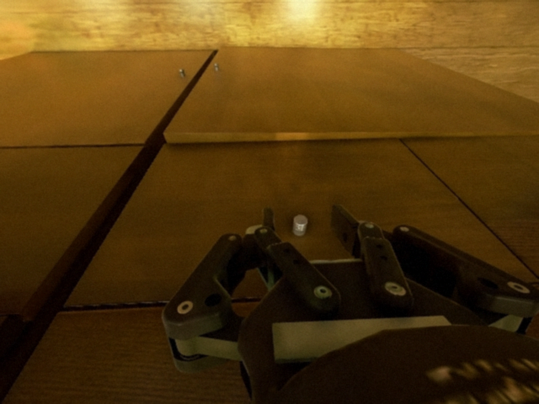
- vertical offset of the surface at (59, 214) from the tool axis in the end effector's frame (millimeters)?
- down by 12 mm
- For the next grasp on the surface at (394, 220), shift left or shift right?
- right
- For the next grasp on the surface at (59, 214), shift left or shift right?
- left
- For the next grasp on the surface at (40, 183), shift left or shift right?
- left
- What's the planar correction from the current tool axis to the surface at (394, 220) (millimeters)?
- right by 94 mm and down by 15 mm
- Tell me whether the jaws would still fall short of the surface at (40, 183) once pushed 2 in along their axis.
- yes
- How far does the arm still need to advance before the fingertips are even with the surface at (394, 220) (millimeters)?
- about 13 mm
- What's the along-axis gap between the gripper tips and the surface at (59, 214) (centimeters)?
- about 4.1 cm
